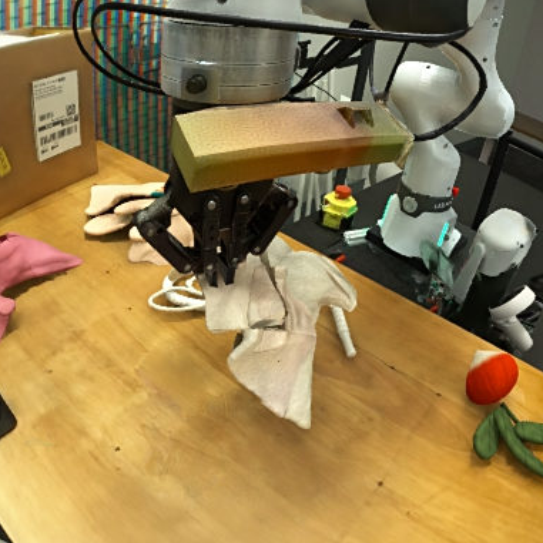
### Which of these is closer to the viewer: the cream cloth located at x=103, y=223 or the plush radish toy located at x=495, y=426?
the plush radish toy

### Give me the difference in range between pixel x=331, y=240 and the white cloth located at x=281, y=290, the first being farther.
around 624 mm

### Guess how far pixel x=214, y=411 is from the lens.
around 454 mm

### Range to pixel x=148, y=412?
around 443 mm

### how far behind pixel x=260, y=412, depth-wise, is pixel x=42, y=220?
around 266 mm

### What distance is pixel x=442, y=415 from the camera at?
around 467 mm

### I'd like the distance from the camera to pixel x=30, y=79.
around 641 mm

